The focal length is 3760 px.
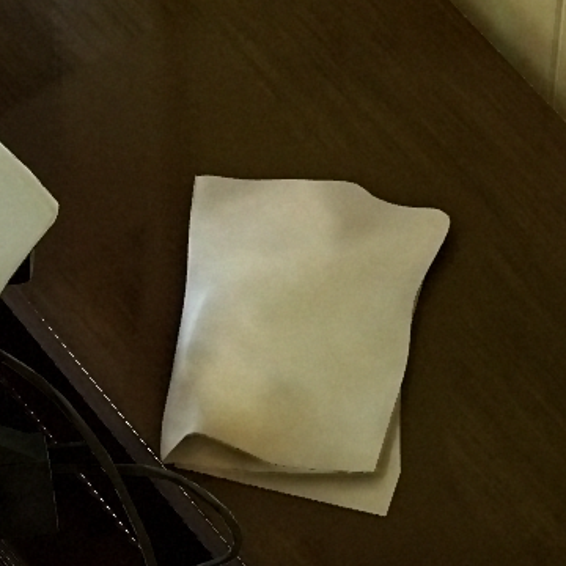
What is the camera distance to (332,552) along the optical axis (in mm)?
1652

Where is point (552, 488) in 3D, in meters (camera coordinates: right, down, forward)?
(0.120, 0.091, 1.672)

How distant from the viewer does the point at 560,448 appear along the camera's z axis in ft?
5.524

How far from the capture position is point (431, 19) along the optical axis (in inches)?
71.82

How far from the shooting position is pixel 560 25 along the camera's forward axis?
180.6 centimetres

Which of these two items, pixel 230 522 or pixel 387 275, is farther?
pixel 387 275

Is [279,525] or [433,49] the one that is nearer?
[279,525]

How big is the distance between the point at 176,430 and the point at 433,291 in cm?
14.4

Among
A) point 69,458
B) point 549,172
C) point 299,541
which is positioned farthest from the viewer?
point 549,172

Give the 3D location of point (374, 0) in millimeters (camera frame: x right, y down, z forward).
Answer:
(45, -137, 1831)

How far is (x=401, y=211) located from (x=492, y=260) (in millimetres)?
48

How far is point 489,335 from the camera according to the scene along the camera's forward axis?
5.638 ft

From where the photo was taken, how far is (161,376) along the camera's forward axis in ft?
5.590

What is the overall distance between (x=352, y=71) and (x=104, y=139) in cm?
12.5

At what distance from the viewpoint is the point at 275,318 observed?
5.639 feet

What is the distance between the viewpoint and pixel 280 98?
5.892 ft

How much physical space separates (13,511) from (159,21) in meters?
0.387
